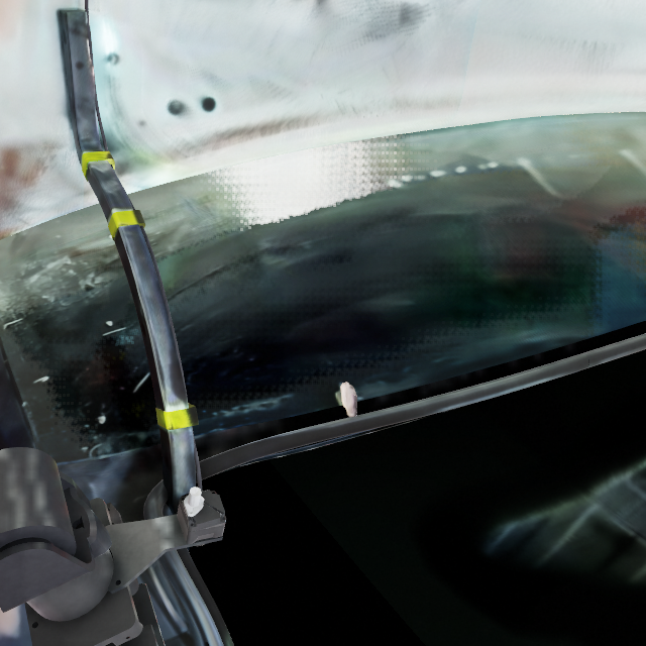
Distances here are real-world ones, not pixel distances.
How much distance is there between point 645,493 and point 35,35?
4.481 feet

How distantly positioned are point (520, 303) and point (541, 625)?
0.729 m

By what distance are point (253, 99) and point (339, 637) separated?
3.036ft

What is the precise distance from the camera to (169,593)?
2.553 ft

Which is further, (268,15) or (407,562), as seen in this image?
(407,562)

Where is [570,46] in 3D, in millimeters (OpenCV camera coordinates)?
(335, -373, 1222)

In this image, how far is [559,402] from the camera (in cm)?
186.3

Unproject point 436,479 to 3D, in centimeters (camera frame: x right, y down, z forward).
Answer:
(23.9, 33.0, 189.9)

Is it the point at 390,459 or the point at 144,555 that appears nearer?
the point at 144,555

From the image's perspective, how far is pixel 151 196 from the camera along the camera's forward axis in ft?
3.582

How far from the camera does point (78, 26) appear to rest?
0.837 m

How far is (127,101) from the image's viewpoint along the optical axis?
36.14 inches

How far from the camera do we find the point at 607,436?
1.763 metres

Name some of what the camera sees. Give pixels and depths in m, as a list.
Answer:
- pinkish-white flake (350, 409): 0.921 m

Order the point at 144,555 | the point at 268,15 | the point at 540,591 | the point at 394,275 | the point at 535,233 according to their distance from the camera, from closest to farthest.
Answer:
the point at 144,555
the point at 268,15
the point at 394,275
the point at 535,233
the point at 540,591

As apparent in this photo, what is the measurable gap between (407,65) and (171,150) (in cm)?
32.4

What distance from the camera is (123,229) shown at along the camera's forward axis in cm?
80.5

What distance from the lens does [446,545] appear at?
5.645 ft
